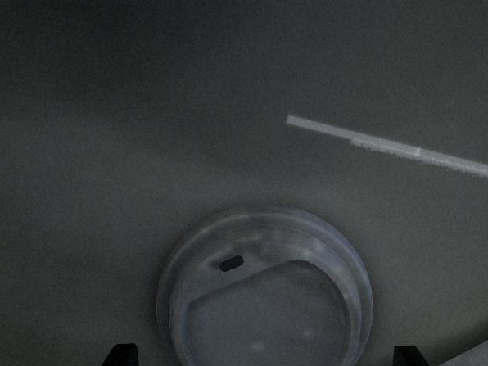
Q: How far should the fingers shift up or down, in the wrist frame, to be in line with the plastic lid (cm)?
A: up 1.3 centimetres
Q: How far should the fingers shift up or down, in the wrist frame, to be in line with the spot at [104, 238] (cm)?
A: up 3.3 centimetres
Q: How far should the fingers shift up or down, in the wrist frame, to be in line with the spot at [422, 21] (cm)?
A: up 11.7 centimetres
Q: How far should the fingers shift up or down, in the wrist frame, to be in line with the spot at [264, 348] (cm)?
A: down 0.8 centimetres
Q: Looking at the image, does the spot at [422, 21] sit to the right of the end effector?
A: yes
Q: Along the tool's pointing axis, how far past the tip is the plastic lid (cm)?
A: 1.1 centimetres
Q: Looking at the image, how far left or right of the fingertips is the plastic lid (cm)?
A: right 1.3 centimetres
Q: How far forward of the tool tip is the spot at [104, 238], along the tool axis (cm)?
A: 2.5 centimetres
